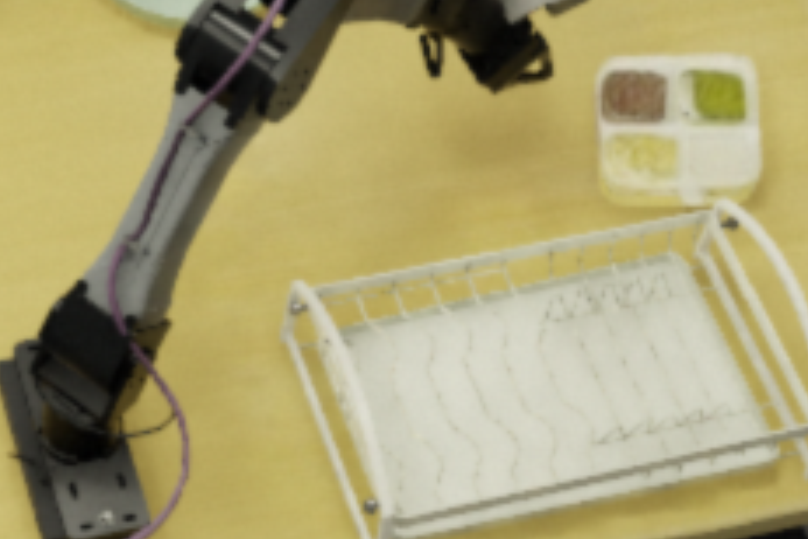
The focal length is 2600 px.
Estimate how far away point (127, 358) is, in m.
2.037
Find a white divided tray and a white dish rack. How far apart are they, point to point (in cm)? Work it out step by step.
White divided tray: at (662, 103), depth ≈ 250.7 cm
White dish rack: at (711, 222), depth ≈ 234.5 cm
Offset in the image plane ≈ 11.3 cm
Depth offset = 250.7 − 234.5 = 16.2 cm
Distance = √(offset in the image plane² + depth offset²) = √(11.3² + 16.2²) = 19.8 cm
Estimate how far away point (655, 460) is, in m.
2.159
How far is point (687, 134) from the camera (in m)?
2.469
